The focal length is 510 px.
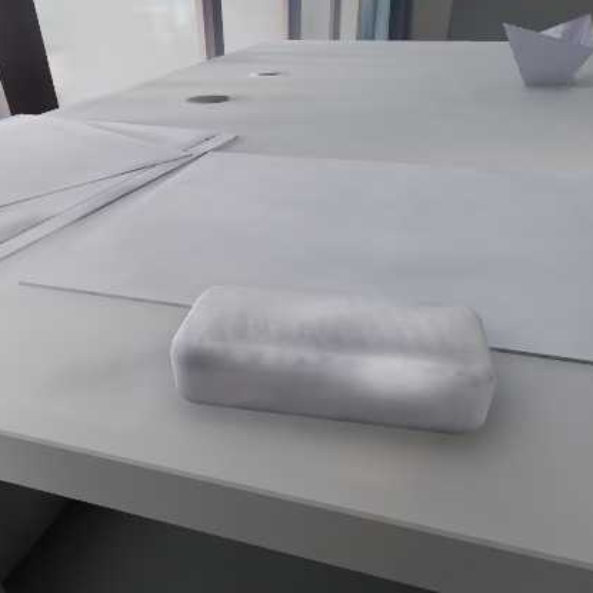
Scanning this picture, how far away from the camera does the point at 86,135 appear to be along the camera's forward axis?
44.1 centimetres

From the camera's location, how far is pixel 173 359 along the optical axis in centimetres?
14.6

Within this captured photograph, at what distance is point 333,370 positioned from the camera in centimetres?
13.7

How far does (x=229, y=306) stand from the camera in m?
0.162

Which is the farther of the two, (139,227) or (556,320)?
(139,227)

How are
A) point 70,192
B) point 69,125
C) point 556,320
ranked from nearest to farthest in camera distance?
point 556,320 → point 70,192 → point 69,125

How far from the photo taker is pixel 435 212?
0.958 feet

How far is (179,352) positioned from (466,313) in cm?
8.8

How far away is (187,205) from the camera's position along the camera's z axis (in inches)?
11.91

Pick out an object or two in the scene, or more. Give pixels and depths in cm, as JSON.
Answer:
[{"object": "small white block", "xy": [407, 376], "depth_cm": 13.5}, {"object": "pale lavender paper boat", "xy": [573, 45], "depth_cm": 61.1}]

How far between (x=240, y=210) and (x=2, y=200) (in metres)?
0.144

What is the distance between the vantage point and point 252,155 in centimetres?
39.4

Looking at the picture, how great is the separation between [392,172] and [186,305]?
0.205 metres

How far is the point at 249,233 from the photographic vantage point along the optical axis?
266 mm

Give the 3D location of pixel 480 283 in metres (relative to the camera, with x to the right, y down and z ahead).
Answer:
(0.078, -0.005, 0.221)

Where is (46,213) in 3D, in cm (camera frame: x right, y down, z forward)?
(-14.2, -4.7, 28.7)

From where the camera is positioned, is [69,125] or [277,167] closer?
[277,167]

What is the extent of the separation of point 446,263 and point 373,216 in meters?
0.063
